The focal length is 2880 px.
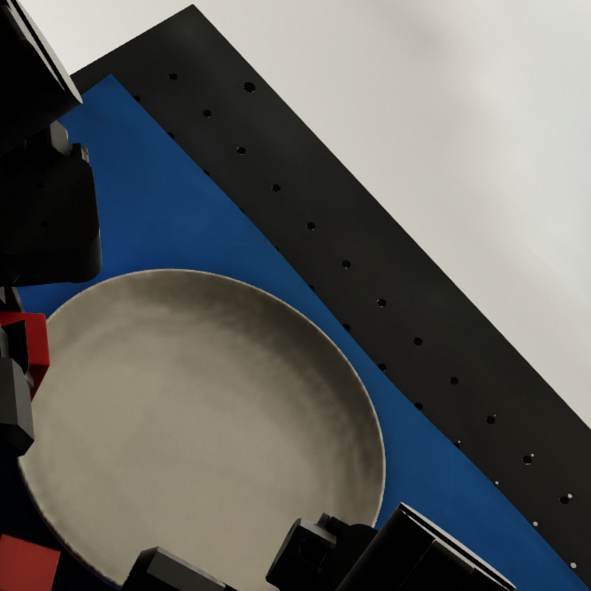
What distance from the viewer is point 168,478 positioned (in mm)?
1467

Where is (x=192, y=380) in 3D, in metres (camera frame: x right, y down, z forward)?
(-0.054, 0.044, 1.502)

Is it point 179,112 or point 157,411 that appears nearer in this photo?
point 157,411

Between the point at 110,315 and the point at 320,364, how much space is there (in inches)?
4.49

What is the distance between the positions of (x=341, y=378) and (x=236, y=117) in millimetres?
182

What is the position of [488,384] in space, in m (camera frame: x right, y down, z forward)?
(0.105, 0.048, 1.568)

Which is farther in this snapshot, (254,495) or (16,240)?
(254,495)

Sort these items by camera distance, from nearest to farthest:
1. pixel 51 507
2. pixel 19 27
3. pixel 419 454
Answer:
pixel 19 27 < pixel 51 507 < pixel 419 454

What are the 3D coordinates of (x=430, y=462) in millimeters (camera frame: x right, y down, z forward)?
(71, 88, 1526)

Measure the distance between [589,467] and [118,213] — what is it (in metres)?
0.289

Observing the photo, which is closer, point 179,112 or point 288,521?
point 288,521

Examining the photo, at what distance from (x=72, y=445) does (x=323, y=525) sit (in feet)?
0.884

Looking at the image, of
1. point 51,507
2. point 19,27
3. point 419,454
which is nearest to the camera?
point 19,27

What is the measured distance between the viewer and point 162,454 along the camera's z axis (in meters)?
1.473

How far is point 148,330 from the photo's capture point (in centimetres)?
150.9

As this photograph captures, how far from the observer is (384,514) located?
1501 millimetres

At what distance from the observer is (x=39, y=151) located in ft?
4.272

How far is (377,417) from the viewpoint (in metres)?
1.531

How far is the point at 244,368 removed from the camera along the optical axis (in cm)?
151.5

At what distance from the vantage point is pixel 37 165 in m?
1.281

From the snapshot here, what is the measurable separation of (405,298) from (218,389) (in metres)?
0.135

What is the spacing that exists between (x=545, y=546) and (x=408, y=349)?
5.18 inches

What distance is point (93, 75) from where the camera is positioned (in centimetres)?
159.3
